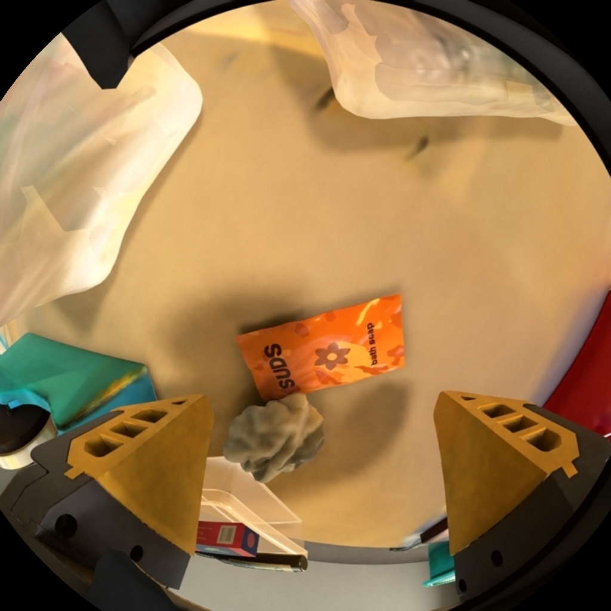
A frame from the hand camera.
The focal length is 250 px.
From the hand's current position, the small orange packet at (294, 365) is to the left.
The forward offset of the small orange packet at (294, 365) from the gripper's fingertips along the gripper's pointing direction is three centimetres.
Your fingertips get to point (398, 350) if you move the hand four centimetres to the right, zero centimetres up and three centimetres forward.
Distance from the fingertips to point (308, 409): three centimetres.
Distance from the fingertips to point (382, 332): five centimetres.
